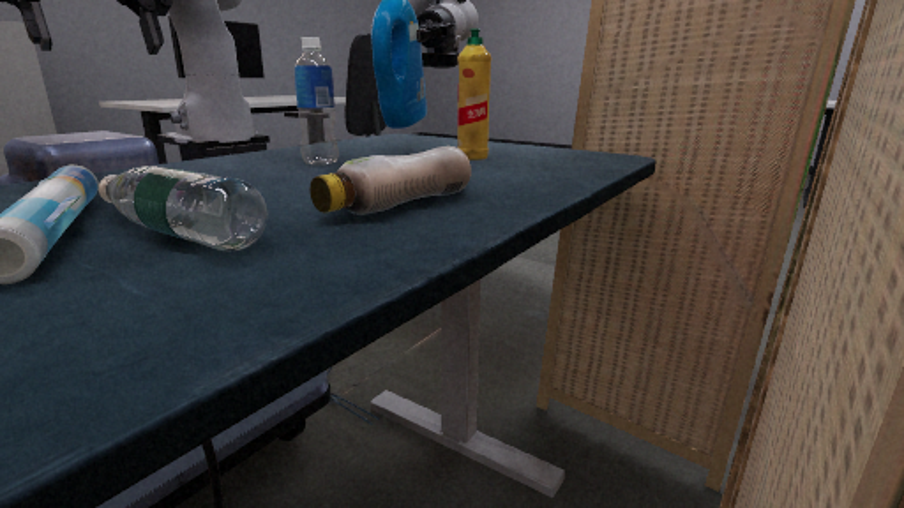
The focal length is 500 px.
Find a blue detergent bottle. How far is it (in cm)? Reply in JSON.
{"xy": [389, 16], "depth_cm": 87.9}
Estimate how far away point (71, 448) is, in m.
0.215
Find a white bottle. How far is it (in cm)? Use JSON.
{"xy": [361, 186], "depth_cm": 54.1}
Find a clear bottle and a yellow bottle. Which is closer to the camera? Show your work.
Clear bottle: at (133, 191), depth: about 47.1 cm
Yellow bottle: at (475, 101), depth: about 91.8 cm
Depths: 47.1 < 91.8
Closer: clear bottle
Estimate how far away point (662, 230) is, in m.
1.086
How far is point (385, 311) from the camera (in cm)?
35.9
